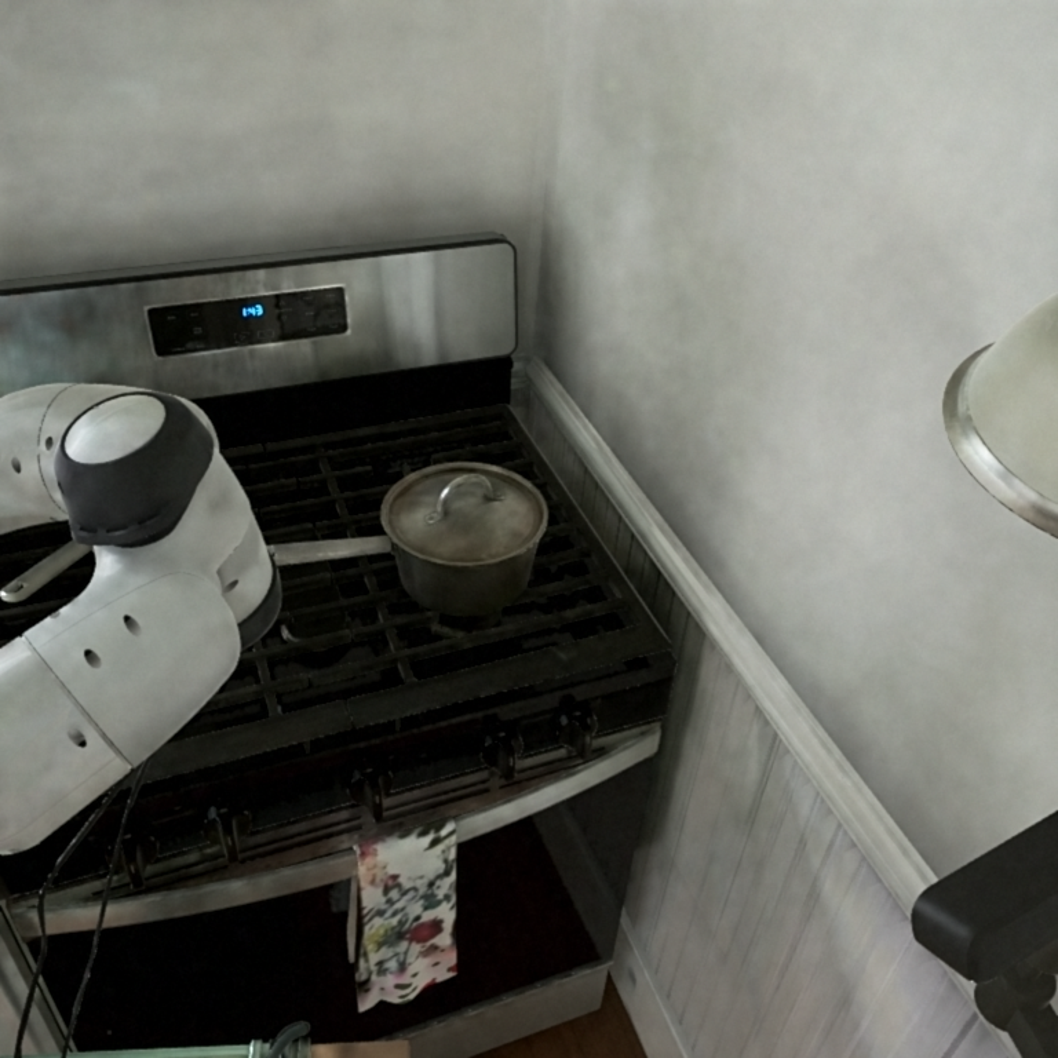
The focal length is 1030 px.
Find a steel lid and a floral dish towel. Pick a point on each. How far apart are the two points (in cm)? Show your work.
Steel lid: at (486, 518), depth ≈ 117.0 cm
Floral dish towel: at (404, 883), depth ≈ 118.2 cm
Difference across the image ≈ 43.1 cm
Depth difference = 118.2 - 117.0 = 1.2 cm
Total distance = sqrt(difference across the image^2 + depth difference^2) = sqrt(43.1^2 + 1.2^2) = 43.1 cm
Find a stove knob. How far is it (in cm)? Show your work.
Location: (573, 734)
Opposite edges: (567, 746), (594, 715)
Size in pixels = sqrt((594 - 567)^2 + (746 - 715)^2) = 41 px
True size ≈ 5.0 cm
Depth = focal length * true size / size in pixels = 1030 * 5.0 / 41 = 125.6 cm
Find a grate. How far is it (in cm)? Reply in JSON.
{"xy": [440, 696], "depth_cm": 110.4}
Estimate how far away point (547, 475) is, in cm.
141.7
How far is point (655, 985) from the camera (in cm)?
167.0
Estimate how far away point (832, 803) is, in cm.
105.7
